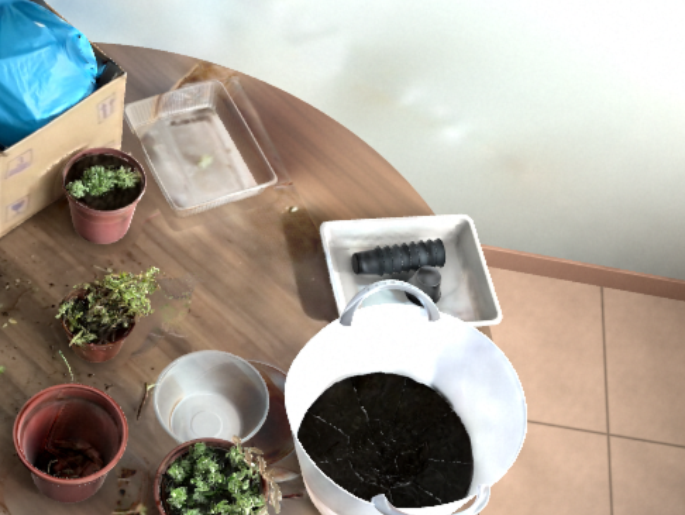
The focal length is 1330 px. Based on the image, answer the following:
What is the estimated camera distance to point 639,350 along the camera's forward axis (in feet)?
10.285

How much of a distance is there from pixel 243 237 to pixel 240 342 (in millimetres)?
199

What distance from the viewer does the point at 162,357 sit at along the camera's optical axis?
2.001 m

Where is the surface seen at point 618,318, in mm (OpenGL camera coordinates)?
(658, -145, -3179)

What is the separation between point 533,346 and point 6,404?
4.909ft

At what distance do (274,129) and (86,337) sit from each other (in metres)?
0.575

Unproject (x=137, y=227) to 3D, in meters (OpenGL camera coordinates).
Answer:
(-0.328, 0.047, -2.131)

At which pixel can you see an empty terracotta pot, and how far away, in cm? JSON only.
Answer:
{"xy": [68, 421], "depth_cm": 186.3}

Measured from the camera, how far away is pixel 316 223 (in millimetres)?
2202

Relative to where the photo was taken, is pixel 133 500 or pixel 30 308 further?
pixel 30 308

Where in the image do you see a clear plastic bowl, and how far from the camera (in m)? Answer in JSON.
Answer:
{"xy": [198, 398], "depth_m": 1.969}

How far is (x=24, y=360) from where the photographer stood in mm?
1956

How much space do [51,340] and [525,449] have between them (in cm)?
128.9

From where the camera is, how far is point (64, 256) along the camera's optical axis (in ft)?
6.806

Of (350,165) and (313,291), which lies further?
(350,165)

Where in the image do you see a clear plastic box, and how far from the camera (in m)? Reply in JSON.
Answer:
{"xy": [216, 154], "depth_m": 2.246}

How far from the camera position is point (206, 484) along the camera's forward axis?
1.753 metres

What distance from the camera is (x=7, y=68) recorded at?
1924 mm

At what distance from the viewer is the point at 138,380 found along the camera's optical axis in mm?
1971

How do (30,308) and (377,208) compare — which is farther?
(377,208)
